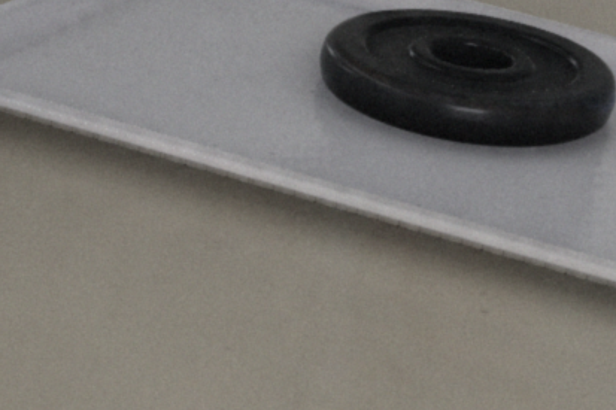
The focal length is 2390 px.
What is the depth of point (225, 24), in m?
0.783
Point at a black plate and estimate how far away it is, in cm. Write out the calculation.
Location: (436, 58)
Endpoints: (319, 53), (615, 103)
Apparent span = √((615 − 319)² + (103 − 53)²) = 300 px
True span ≈ 9.2 cm
Depth = focal length × true span / apparent span = 2390 × 9.2 / 300 = 73.3 cm
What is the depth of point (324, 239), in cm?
63.8
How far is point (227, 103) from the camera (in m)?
0.712
